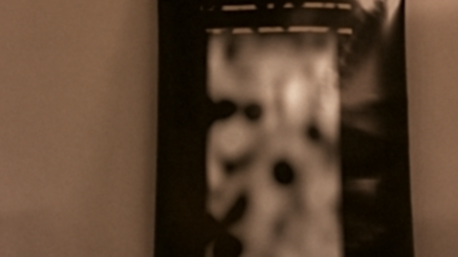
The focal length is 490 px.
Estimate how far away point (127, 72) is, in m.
0.137
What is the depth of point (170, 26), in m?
0.126
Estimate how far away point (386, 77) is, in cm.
12.2
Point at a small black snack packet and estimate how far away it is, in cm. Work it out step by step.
Location: (312, 13)
Edge pixels: (157, 89), (407, 89)
Apparent size = 407 - 157 = 250 px
True size ≈ 6.2 cm
Distance = focal length · true size / apparent size = 490 · 6.2 / 250 = 12.2 cm
